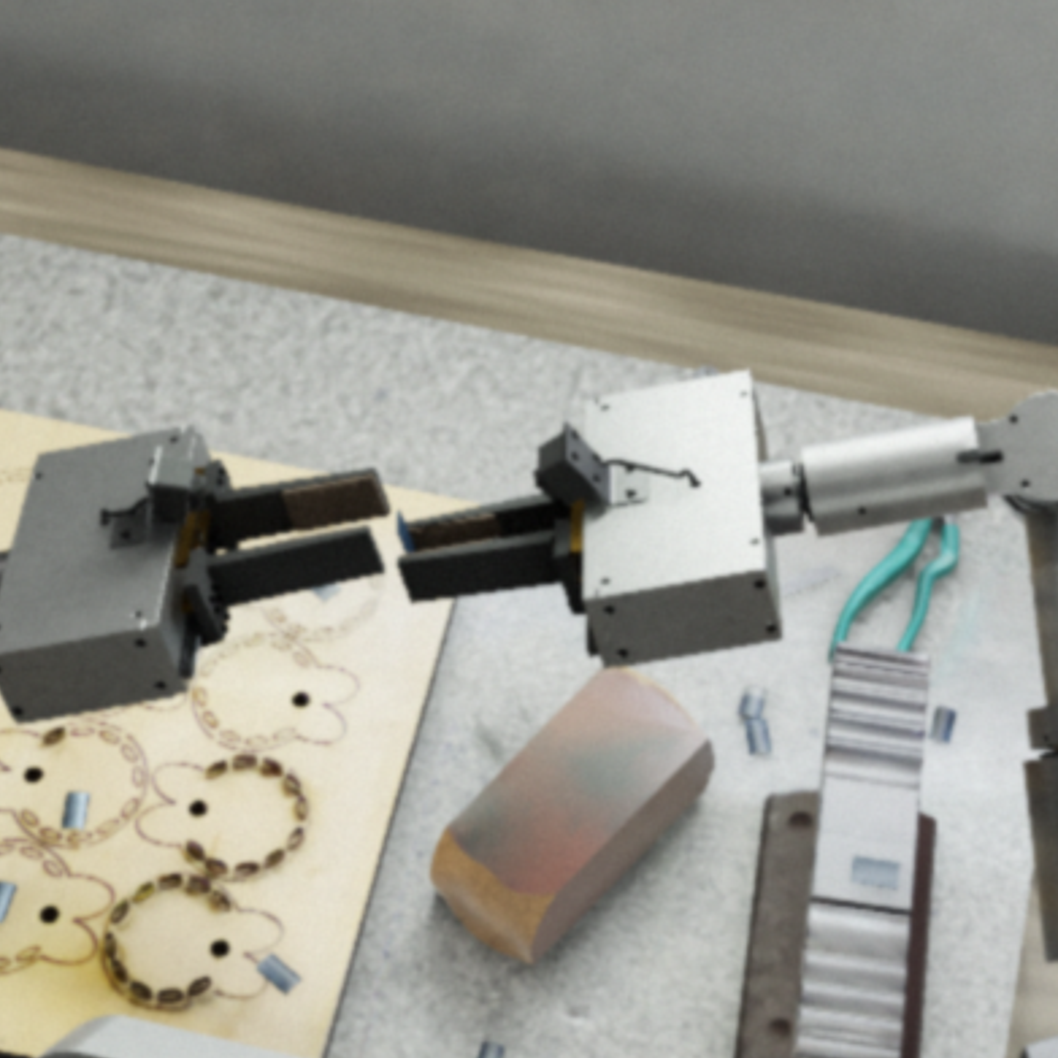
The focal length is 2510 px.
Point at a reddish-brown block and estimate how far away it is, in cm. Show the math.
Location: (512, 832)
Edges: (462, 925), (678, 702)
Apparent span = √((678 - 462)² + (925 - 702)²) = 310 px
True span ≈ 17.3 cm
Depth = focal length × true span / apparent span = 2510 × 17.3 / 310 = 140.1 cm
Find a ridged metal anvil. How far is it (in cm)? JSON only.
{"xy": [851, 945], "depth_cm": 130.0}
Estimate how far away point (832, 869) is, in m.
1.32
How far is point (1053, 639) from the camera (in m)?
1.17
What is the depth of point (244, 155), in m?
1.93
